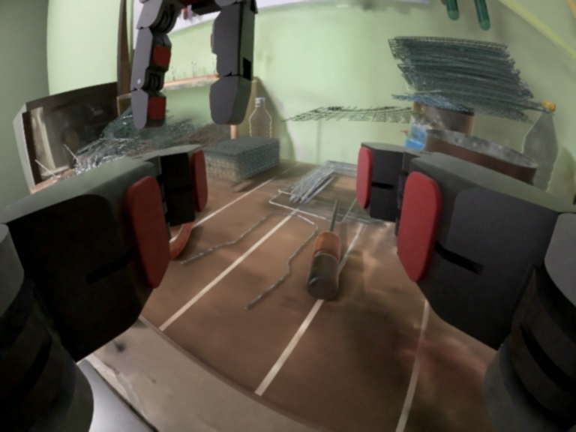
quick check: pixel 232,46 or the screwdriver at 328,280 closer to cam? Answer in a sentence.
The screwdriver at 328,280 is nearer the lens.

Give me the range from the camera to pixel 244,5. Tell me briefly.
Approximately 216 millimetres.

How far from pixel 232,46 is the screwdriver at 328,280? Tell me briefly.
Approximately 251 millimetres.

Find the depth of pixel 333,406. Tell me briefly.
129 millimetres, roughly.

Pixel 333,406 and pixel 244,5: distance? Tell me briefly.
About 367 millimetres apart.

